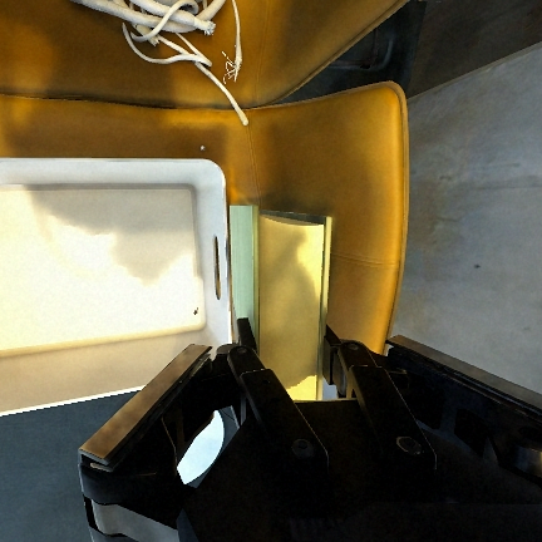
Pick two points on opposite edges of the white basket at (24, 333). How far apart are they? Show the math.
Actual size ≈ 30.4 cm
Opposite edges: (23, 158), (32, 410)
Size in pixels = √((32 - 23)² + (410 - 158)²) = 252 px
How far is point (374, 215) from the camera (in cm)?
30.2
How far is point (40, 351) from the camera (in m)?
0.471
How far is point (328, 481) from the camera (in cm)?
6.6
